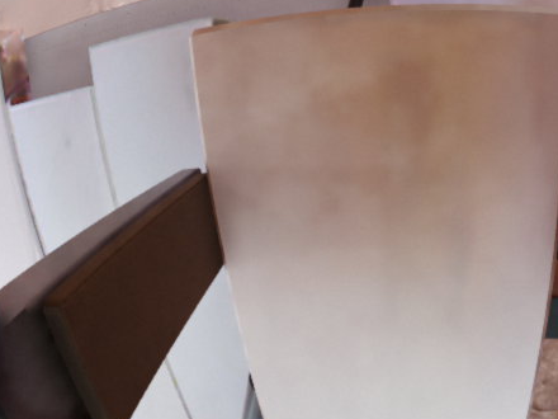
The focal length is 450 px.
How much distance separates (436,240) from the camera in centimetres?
8.1

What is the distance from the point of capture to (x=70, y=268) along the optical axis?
5.2 centimetres

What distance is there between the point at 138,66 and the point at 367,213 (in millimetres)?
168

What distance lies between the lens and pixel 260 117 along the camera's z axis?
0.272ft

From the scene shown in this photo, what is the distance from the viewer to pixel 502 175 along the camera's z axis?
0.073m

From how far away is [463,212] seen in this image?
0.078 metres

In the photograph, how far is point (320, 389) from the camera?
0.101 m

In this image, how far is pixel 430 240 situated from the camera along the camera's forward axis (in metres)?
0.081

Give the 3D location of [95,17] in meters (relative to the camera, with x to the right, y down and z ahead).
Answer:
(-0.112, -0.112, 0.240)

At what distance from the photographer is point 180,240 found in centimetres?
7.8

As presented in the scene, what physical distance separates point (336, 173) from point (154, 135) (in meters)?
0.158

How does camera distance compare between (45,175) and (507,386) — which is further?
(45,175)

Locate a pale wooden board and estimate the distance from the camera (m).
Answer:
(425,140), 0.076 m

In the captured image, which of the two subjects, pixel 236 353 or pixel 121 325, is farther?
pixel 236 353

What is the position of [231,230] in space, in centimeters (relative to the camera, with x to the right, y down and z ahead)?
(-1.0, 0.4, 9.3)

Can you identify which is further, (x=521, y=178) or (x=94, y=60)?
(x=94, y=60)

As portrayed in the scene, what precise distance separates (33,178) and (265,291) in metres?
0.222
